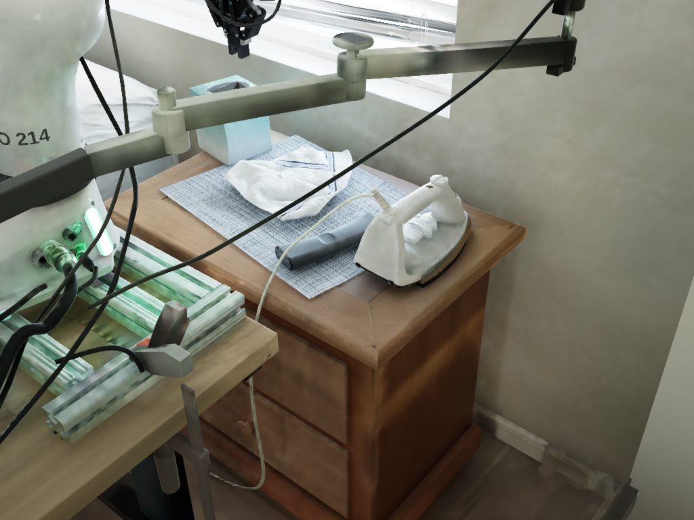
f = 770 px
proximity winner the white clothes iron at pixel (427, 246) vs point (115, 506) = The white clothes iron at pixel (427, 246)
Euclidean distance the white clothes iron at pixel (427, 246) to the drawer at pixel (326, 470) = 1.5 feet
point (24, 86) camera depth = 2.8 feet
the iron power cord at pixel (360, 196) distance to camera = 3.7 feet
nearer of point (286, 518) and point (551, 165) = Point (551, 165)
